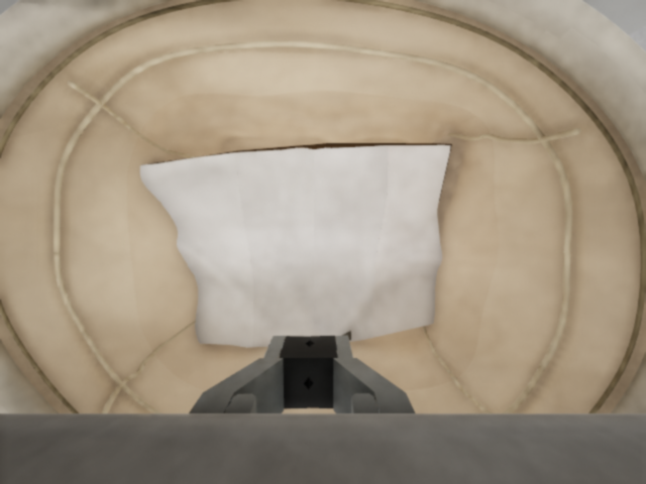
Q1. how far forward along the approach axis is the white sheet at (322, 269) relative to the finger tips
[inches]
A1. I'd say 5.9in.

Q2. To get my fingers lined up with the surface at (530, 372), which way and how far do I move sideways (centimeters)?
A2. Something like 12.3cm right.

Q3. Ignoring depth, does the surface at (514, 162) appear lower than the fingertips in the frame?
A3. No.

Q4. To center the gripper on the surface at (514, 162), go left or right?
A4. Right, judging by the image.

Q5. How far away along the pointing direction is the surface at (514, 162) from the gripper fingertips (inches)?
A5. Roughly 2.3in.

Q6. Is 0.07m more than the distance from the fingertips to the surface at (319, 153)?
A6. no

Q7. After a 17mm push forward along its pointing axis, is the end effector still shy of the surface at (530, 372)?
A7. yes

